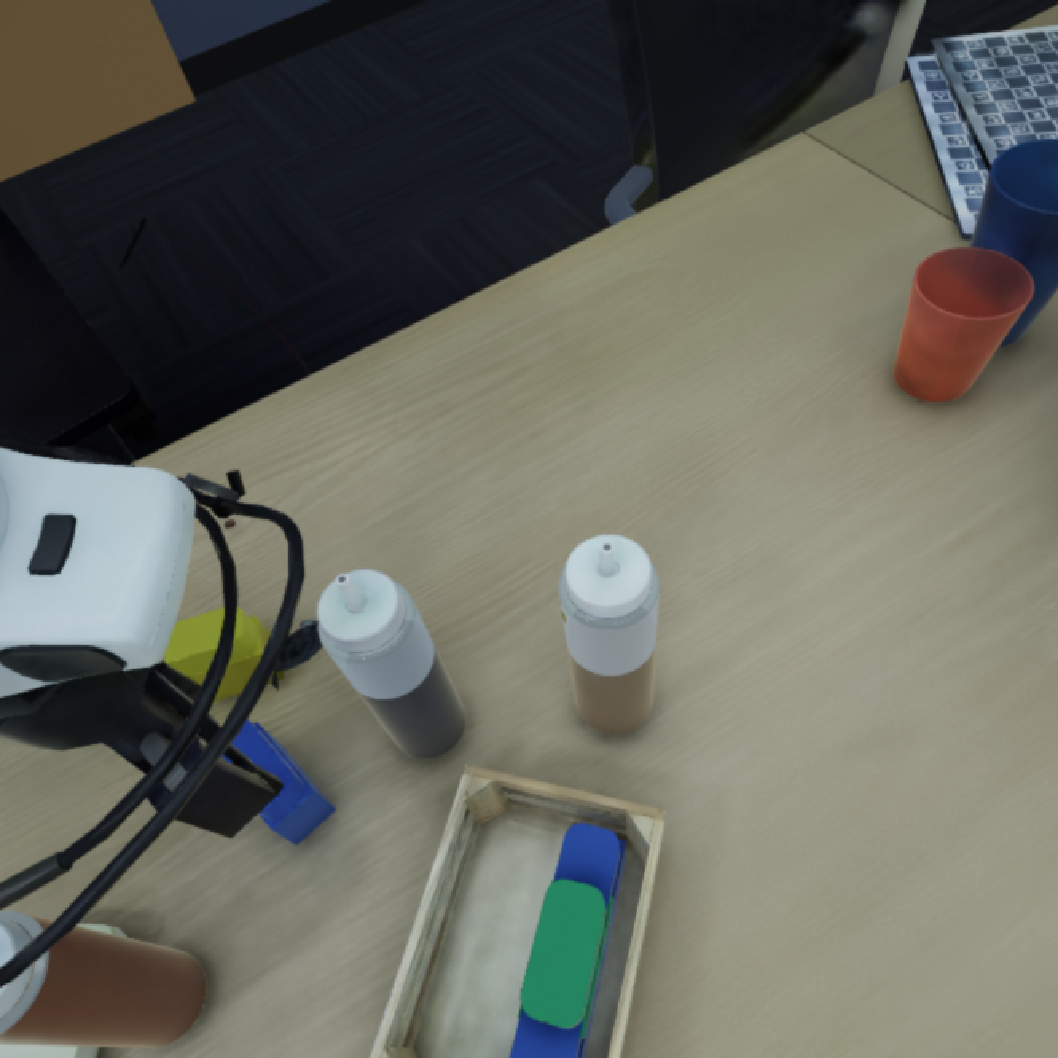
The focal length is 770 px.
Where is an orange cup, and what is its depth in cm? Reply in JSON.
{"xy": [955, 351], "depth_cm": 53.2}
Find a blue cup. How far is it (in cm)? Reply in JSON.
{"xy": [1039, 201], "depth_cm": 56.0}
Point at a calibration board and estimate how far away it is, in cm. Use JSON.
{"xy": [940, 109], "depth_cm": 76.0}
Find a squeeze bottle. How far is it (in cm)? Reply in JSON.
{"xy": [70, 1010], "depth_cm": 32.4}
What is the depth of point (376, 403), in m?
0.648
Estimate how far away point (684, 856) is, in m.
0.437
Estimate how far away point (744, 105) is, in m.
0.947
